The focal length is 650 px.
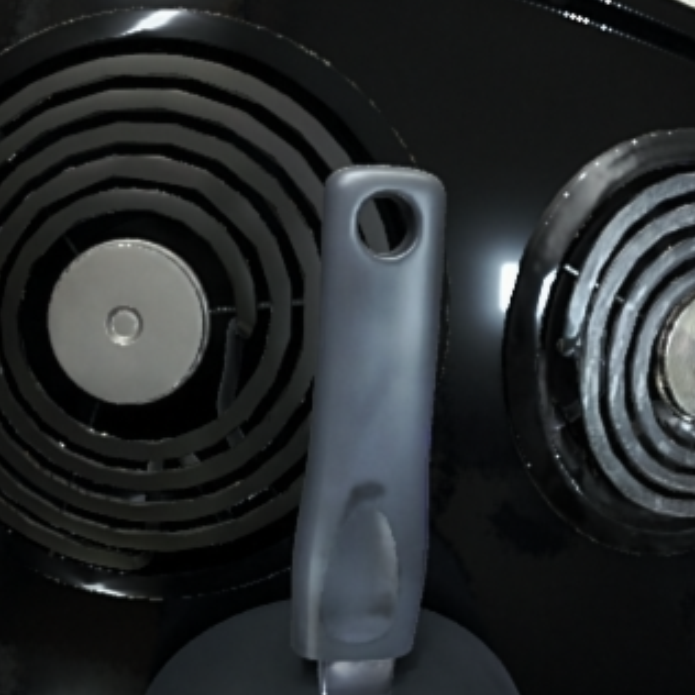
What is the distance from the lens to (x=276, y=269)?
21.8 centimetres

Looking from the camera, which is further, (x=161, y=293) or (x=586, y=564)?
(x=586, y=564)

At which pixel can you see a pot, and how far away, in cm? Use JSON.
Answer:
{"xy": [361, 478], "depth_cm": 15.3}

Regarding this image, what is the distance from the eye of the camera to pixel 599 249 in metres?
0.23

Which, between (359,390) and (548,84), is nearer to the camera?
(359,390)

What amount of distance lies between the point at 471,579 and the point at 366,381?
6.09 inches

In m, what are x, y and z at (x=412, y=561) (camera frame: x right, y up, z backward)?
(0.018, -0.056, -0.164)

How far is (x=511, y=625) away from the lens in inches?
10.60

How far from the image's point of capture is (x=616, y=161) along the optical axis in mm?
231

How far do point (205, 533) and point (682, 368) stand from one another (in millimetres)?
202

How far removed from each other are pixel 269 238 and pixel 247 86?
0.174ft

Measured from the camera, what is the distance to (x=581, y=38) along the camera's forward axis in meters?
0.23

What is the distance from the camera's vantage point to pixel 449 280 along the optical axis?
23.9 cm

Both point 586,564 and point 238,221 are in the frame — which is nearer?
point 238,221

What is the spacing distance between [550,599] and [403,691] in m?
0.11

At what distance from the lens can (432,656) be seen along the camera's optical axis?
0.684 ft

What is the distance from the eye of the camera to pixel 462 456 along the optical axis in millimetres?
252

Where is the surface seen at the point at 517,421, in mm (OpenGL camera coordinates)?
(67, -28, -246)
